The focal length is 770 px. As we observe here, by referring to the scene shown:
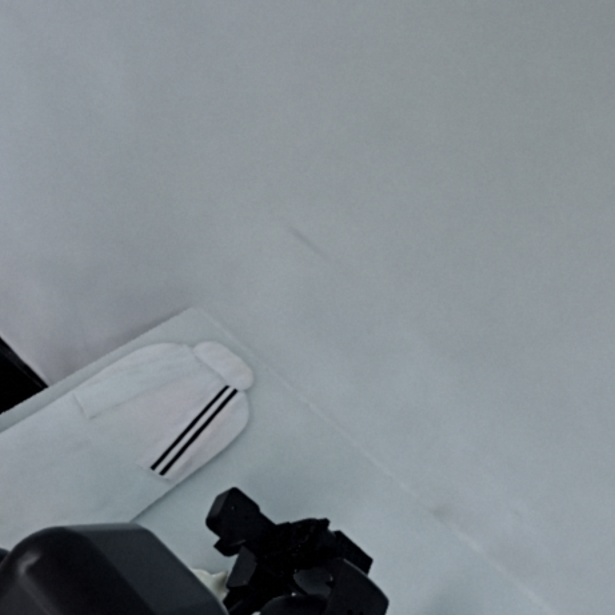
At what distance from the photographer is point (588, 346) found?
0.991 metres

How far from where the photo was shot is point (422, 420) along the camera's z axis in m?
1.252

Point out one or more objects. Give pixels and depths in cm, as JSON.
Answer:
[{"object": "white cloth", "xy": [180, 427], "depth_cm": 129.0}]

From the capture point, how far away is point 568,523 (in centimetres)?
113.8

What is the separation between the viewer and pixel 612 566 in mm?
1116

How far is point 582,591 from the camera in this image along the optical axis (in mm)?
1176

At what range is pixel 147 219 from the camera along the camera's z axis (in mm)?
1521

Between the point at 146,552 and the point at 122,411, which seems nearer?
the point at 146,552

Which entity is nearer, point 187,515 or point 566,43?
point 566,43

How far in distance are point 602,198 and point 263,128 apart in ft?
1.797

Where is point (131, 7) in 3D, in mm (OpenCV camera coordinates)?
(-293, -504, 1297)

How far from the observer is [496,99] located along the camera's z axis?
3.055ft

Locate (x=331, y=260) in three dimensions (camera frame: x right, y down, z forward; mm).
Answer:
(41, -76, 1238)

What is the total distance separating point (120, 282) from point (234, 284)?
366mm

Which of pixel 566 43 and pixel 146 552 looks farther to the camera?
pixel 566 43

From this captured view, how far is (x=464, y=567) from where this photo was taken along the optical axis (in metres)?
1.260

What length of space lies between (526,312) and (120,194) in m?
0.872

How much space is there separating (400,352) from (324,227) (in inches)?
9.17
